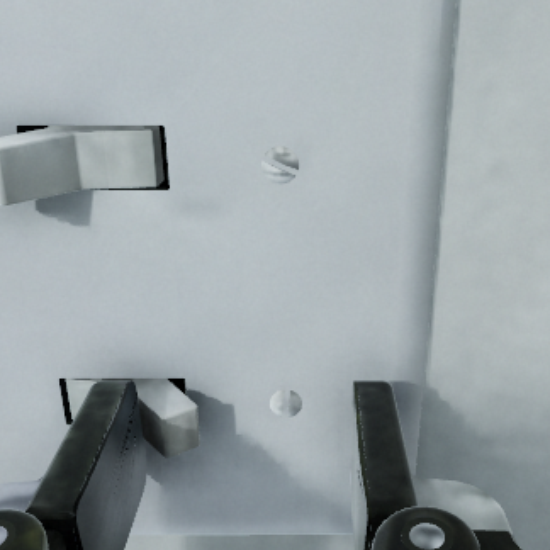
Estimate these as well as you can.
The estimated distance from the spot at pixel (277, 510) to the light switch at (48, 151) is 81 mm.
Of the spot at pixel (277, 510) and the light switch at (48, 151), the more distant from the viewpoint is the spot at pixel (277, 510).
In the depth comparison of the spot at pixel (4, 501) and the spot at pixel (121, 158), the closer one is the spot at pixel (4, 501).
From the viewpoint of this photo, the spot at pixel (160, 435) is 124 mm away.
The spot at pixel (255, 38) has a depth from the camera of 113 mm.
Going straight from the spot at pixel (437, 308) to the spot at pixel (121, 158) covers 61 mm.
